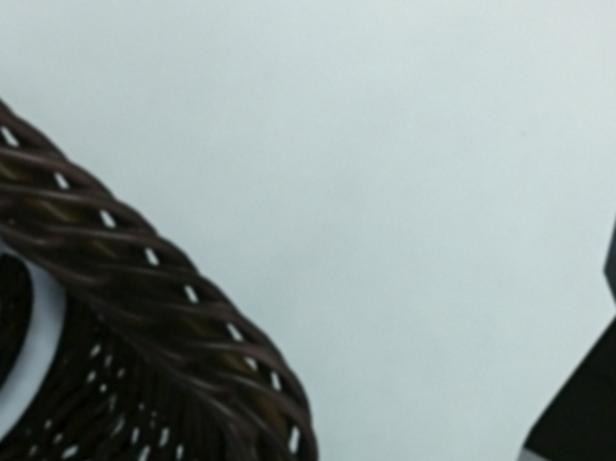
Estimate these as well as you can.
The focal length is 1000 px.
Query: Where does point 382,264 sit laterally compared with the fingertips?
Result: 4.2 cm to the right
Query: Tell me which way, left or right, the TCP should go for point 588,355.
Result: Right
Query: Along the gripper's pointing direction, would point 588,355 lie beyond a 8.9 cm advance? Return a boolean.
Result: True
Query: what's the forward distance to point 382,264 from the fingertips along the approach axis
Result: 12.7 cm
